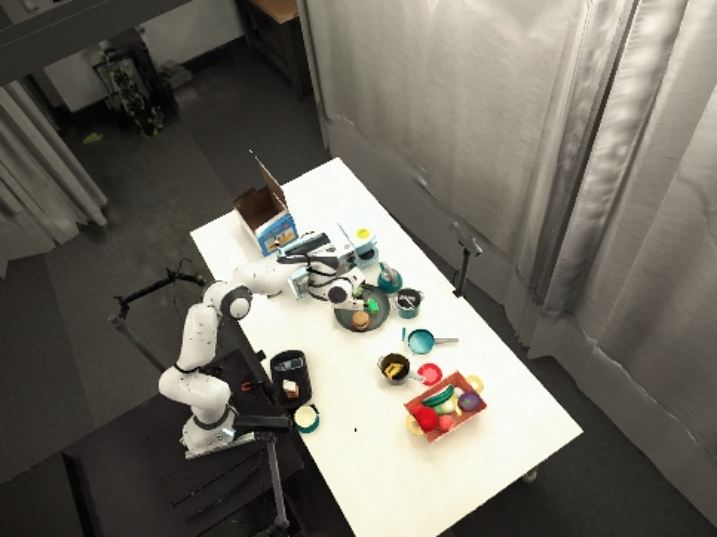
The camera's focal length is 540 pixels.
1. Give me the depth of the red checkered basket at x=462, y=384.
Around 7.0 feet
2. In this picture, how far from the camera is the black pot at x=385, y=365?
Around 7.4 feet
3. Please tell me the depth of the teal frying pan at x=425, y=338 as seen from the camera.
Around 7.6 feet
